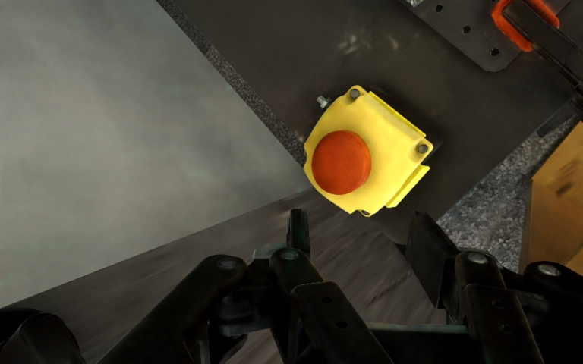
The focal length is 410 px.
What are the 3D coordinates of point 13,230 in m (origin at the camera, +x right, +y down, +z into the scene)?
(-0.378, 0.065, 0.556)

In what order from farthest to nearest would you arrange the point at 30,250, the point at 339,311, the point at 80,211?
the point at 80,211 → the point at 30,250 → the point at 339,311

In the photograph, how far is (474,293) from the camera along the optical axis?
0.332 ft

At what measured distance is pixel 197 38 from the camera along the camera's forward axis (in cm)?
134.7

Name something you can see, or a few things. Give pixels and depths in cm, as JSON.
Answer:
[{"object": "yellow emergency stop button", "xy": [371, 148], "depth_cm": 26.9}]

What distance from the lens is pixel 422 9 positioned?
299 mm

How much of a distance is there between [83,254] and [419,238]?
569 mm

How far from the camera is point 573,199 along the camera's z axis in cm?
89.2

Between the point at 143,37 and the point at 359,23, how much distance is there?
0.997 m

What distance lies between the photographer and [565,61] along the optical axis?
0.779 feet

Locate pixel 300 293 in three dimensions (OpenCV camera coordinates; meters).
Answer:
(0.002, 0.027, 0.099)

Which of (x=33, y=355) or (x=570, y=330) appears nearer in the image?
(x=570, y=330)

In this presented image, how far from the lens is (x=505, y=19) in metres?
0.274

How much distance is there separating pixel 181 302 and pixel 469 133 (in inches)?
10.71

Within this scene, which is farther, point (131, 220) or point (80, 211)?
point (131, 220)

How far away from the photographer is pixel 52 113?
0.749 metres

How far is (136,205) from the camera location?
72.4cm

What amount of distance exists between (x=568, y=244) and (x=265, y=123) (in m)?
0.874
